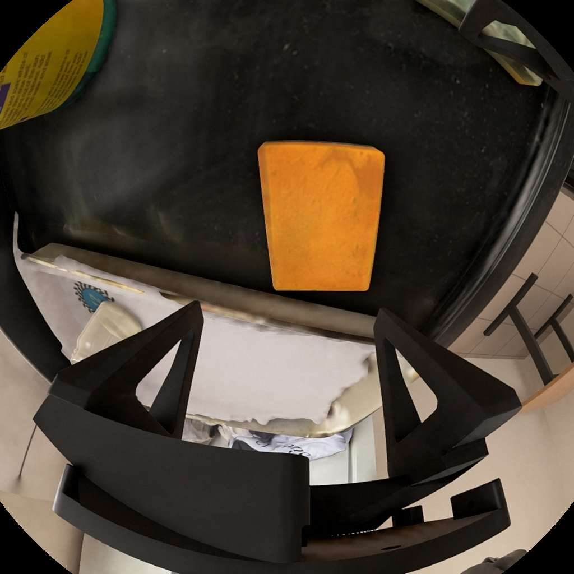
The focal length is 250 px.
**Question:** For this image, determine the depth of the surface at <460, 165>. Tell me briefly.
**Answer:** The range from the camera to the surface at <460, 165> is 12.6 centimetres.

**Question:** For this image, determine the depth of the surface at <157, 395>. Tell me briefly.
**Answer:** The range from the camera to the surface at <157, 395> is 9.1 centimetres.

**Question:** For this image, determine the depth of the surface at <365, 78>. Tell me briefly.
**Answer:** The range from the camera to the surface at <365, 78> is 10.1 centimetres.

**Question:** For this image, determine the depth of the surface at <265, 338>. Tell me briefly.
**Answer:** The range from the camera to the surface at <265, 338> is 23.5 centimetres.

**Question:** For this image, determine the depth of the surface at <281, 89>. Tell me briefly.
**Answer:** The range from the camera to the surface at <281, 89> is 11.0 centimetres.

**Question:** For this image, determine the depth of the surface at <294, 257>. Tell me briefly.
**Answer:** The range from the camera to the surface at <294, 257> is 16.2 centimetres.

